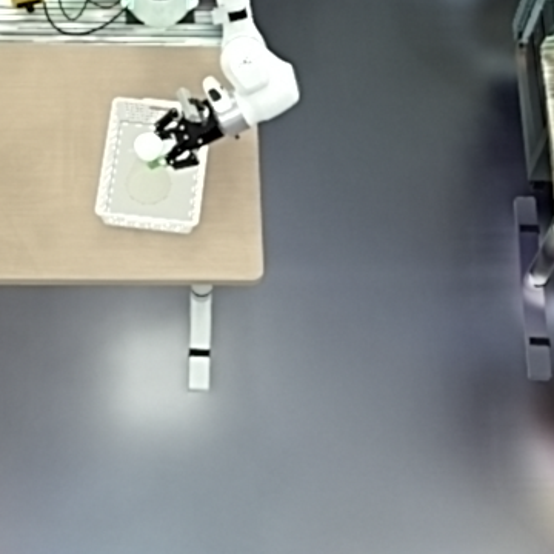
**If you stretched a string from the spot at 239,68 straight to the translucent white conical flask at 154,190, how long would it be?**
roughly 0.3 m

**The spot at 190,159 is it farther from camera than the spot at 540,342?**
no

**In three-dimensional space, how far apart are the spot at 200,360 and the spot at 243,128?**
roughly 0.9 m

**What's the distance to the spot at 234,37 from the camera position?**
roughly 3.0 m

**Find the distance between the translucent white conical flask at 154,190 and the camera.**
roughly 3.1 m

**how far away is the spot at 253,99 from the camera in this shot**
roughly 3.0 m

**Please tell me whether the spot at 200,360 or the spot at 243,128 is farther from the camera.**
the spot at 200,360

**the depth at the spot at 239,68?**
roughly 2.9 m

